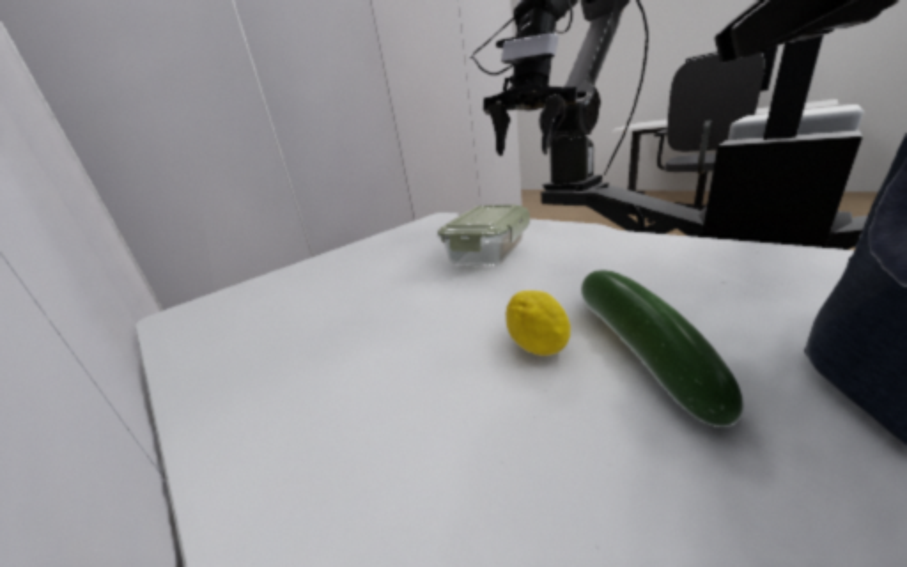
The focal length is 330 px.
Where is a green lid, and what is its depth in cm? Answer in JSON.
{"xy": [486, 224], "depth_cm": 42.8}
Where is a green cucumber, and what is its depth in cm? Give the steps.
Location: (624, 302)
Opposite edges: (592, 271), (740, 418)
Size in the image = √((740 − 592)² + (418 − 271)²) = 209 px
Physical size ≈ 15.1 cm
Distance = focal length × physical size / size in the image = 330 × 15.1 / 209 = 23.8 cm
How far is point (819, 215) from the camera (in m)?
0.517
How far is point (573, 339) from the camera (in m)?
0.283
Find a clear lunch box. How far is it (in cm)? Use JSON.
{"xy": [498, 245], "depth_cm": 42.9}
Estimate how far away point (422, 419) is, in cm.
22.6
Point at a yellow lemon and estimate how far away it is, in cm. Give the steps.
Location: (532, 328)
Opposite edges: (506, 323), (569, 323)
Size in the image = 569 − 506 = 63 px
Physical size ≈ 4.9 cm
Distance = focal length × physical size / size in the image = 330 × 4.9 / 63 = 25.7 cm
